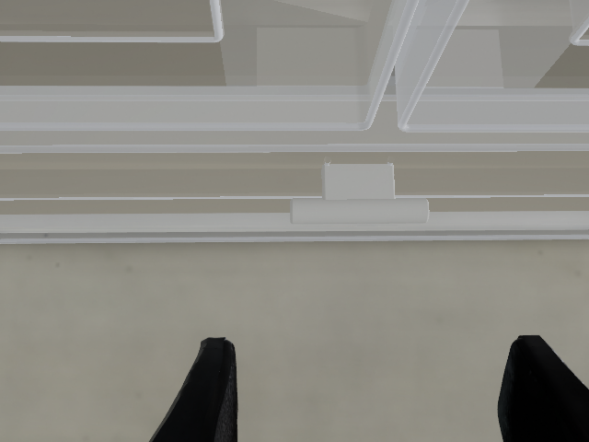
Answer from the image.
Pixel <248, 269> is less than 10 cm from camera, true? no
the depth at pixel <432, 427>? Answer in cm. around 23.6 cm
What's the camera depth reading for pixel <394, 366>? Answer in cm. around 24.1 cm
